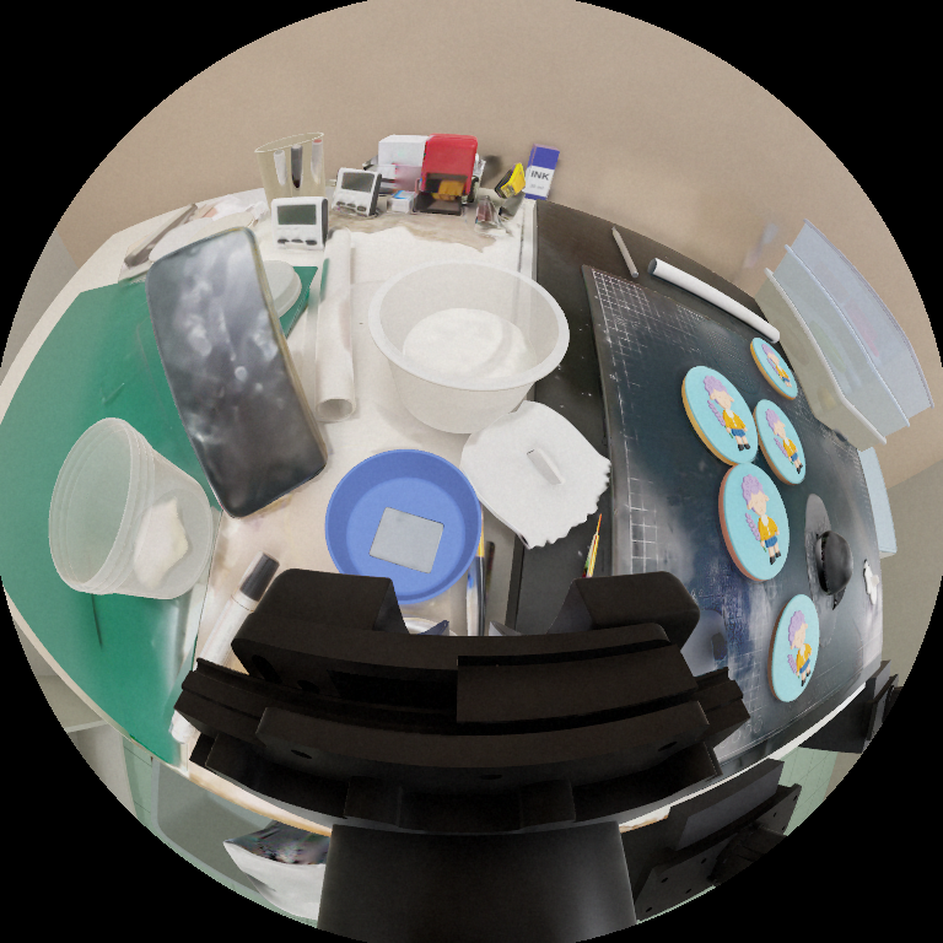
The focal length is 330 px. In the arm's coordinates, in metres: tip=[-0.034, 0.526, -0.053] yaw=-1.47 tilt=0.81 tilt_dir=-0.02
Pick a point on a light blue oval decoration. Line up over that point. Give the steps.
Light blue oval decoration: at (710, 405)
Spot straight below the gripper: (462, 623)
Error right in the picture ≈ 0.199 m
Error up in the picture ≈ 0.151 m
Picture right, in the arm's axes = (cos(yaw), sin(yaw)) = (cos(-1.47), sin(-1.47)) = (0.101, -0.995)
Picture up, in the arm's axes = (-sin(yaw), cos(yaw)) = (0.995, 0.101)
Move = error right · picture right + error up · picture up = 0.199 · (0.101, -0.995) + 0.151 · (0.995, 0.101) = (0.170, -0.183) m
Target = tip + move = (-0.034, 0.526) + (0.170, -0.183) = (0.136, 0.343) m
Distance to move = √(0.170² + (-0.183)²) = 0.250 m
Lined up before moving (within 0.02 m)? 0.250 ≥ 0.02, so no
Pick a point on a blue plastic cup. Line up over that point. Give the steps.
Blue plastic cup: at (361, 486)
Spot straight below the gripper: (462, 623)
Error right in the picture ≈ -0.060 m
Error up in the picture ≈ 0.073 m
Picture right, in the arm's axes = (cos(yaw), sin(yaw)) = (cos(-1.47), sin(-1.47)) = (0.101, -0.995)
Picture up, in the arm's axes = (-sin(yaw), cos(yaw)) = (0.995, 0.101)
Move = error right · picture right + error up · picture up = -0.060 · (0.101, -0.995) + 0.073 · (0.995, 0.101) = (0.067, 0.067) m
Target = tip + move = (-0.034, 0.526) + (0.067, 0.067) = (0.033, 0.593) m
Distance to move = √(0.067² + 0.067²) = 0.095 m
Lined up before moving (within 0.02 m)? 0.095 ≥ 0.02, so no
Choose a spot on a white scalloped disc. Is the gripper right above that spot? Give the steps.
White scalloped disc: at (534, 480)
Spot straight below the gripper: (462, 623)
Error right in the picture ≈ 0.036 m
Error up in the picture ≈ 0.079 m
Picture right, in the arm's axes = (cos(yaw), sin(yaw)) = (cos(-1.47), sin(-1.47)) = (0.101, -0.995)
Picture up, in the arm's axes = (-sin(yaw), cos(yaw)) = (0.995, 0.101)
Move = error right · picture right + error up · picture up = 0.036 · (0.101, -0.995) + 0.079 · (0.995, 0.101) = (0.082, -0.028) m
Target = tip + move = (-0.034, 0.526) + (0.082, -0.028) = (0.048, 0.498) m
Distance to move = √(0.082² + (-0.028)²) = 0.087 m
Lined up (within 0.02 m)? 0.087 ≥ 0.02, so no
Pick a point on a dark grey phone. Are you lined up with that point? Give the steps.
Dark grey phone: at (220, 339)
Spot straight below the gripper: (462, 623)
Error right in the picture ≈ -0.147 m
Error up in the picture ≈ 0.130 m
Picture right, in the arm's axes = (cos(yaw), sin(yaw)) = (cos(-1.47), sin(-1.47)) = (0.101, -0.995)
Picture up, in the arm's axes = (-sin(yaw), cos(yaw)) = (0.995, 0.101)
Move = error right · picture right + error up · picture up = -0.147 · (0.101, -0.995) + 0.130 · (0.995, 0.101) = (0.115, 0.159) m
Target = tip + move = (-0.034, 0.526) + (0.115, 0.159) = (0.081, 0.685) m
Distance to move = √(0.115² + 0.159²) = 0.196 m
Lined up (within 0.02 m)? 0.196 ≥ 0.02, so no
